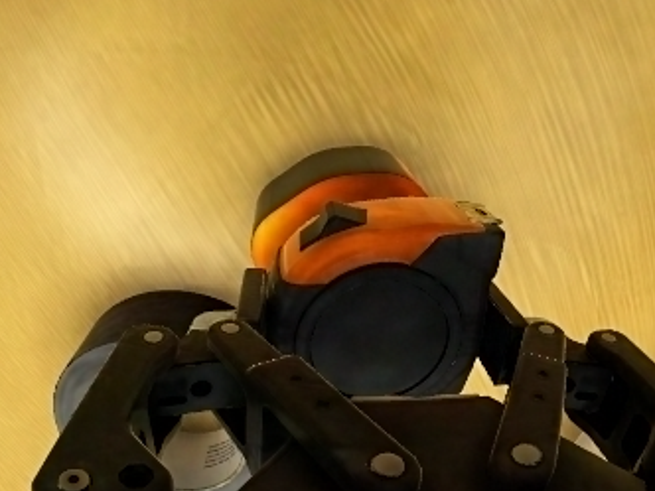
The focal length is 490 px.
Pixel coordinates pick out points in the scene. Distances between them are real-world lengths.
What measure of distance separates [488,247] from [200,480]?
20.6 centimetres

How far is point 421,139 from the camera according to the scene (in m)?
0.223

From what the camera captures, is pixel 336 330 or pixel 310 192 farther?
pixel 310 192

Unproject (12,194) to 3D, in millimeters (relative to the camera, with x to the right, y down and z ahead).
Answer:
(-166, -26, 220)

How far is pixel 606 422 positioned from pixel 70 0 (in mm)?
270

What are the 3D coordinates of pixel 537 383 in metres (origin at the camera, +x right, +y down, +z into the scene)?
(0.045, 0.030, 0.095)

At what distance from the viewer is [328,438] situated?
78mm

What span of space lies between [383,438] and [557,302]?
0.222 m

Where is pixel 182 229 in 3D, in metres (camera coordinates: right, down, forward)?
(-0.072, -0.008, 0.233)

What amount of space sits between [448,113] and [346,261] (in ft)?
0.394

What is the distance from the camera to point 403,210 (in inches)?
5.79

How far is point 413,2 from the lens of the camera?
198 mm

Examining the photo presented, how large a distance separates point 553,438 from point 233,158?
0.183 m

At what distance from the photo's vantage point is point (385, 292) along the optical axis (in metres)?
0.137

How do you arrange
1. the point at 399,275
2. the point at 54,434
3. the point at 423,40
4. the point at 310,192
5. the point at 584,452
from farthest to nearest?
the point at 54,434 → the point at 423,40 → the point at 310,192 → the point at 399,275 → the point at 584,452

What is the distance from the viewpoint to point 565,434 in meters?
0.308

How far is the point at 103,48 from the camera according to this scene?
0.196m

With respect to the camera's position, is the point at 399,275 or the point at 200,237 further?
the point at 200,237

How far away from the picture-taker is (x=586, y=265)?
0.255 metres

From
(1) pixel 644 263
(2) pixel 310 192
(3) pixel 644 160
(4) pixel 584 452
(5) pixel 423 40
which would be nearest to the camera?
(4) pixel 584 452

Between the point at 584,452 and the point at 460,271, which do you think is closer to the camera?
the point at 584,452

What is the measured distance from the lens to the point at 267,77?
0.208 metres

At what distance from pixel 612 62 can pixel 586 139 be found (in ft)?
0.143
